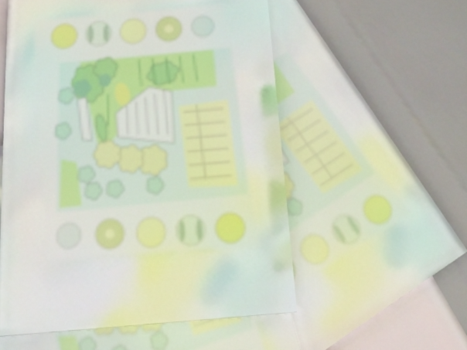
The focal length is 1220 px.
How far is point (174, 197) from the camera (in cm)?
30.1
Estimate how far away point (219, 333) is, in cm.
28.8
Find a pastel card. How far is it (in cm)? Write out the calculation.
Pixel: (167, 133)
Opposite edges: (3, 162), (280, 139)
Apparent size = sqrt((280 - 3)**2 + (162 - 139)**2) = 278 px
Real size ~ 7.0 cm
Distance from the camera = focal length * real size / apparent size = 1220 * 7.0 / 278 = 30.7 cm
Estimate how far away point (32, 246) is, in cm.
29.4
